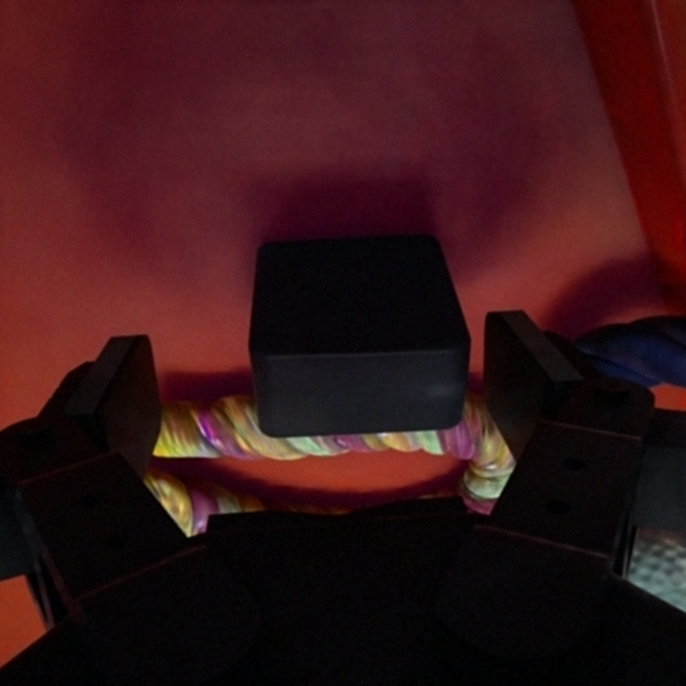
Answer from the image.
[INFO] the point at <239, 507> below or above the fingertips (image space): Below
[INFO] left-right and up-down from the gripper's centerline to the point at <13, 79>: Left 2.3 inches and up 2.2 inches
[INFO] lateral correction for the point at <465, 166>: Right
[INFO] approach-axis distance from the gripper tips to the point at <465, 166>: 0.8 inches
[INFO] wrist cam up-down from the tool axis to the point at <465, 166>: Up 1.5 inches
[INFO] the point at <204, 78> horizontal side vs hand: Left
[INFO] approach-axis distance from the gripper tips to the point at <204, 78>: 0.6 inches
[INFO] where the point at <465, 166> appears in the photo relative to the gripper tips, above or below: Above
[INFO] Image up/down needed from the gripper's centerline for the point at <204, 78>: Up
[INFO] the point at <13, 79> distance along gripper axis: 0.6 inches
